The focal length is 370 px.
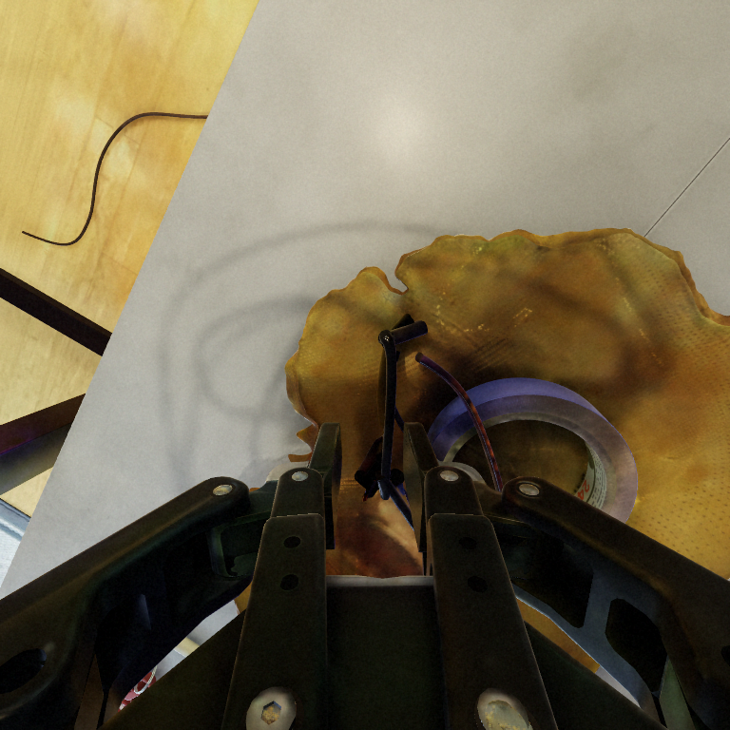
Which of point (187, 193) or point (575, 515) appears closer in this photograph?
point (575, 515)

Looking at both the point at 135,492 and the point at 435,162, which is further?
the point at 135,492

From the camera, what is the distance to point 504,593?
0.185ft

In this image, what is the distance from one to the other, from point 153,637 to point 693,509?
0.23 meters

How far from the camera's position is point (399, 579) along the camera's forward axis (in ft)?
0.22

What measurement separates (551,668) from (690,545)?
188 millimetres

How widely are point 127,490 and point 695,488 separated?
34.6cm

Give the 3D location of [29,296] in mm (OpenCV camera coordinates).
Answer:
(-857, -176, 957)

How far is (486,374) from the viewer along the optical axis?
0.19 metres

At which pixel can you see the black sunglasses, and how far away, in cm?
[374, 480], 15.8 cm

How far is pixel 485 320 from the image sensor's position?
0.553 feet

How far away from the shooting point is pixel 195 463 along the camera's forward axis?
10.12 inches

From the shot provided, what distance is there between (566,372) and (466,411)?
0.182ft

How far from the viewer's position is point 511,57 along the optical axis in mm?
175

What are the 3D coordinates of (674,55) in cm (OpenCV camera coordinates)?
(13.7, -13.7, 16.6)

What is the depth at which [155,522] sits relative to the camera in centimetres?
8.0

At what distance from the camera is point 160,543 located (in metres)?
0.07

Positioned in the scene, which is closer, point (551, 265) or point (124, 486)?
point (551, 265)
